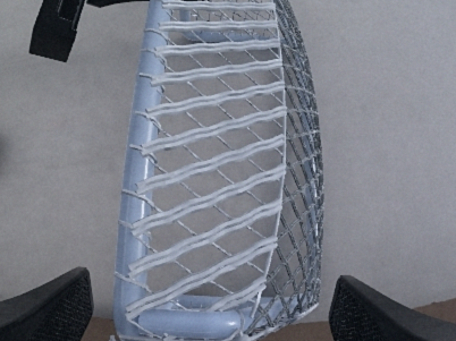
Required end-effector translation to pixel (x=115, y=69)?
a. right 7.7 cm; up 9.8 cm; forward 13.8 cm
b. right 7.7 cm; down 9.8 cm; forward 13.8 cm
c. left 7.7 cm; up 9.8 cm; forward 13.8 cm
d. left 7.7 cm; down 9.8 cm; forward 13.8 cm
c.
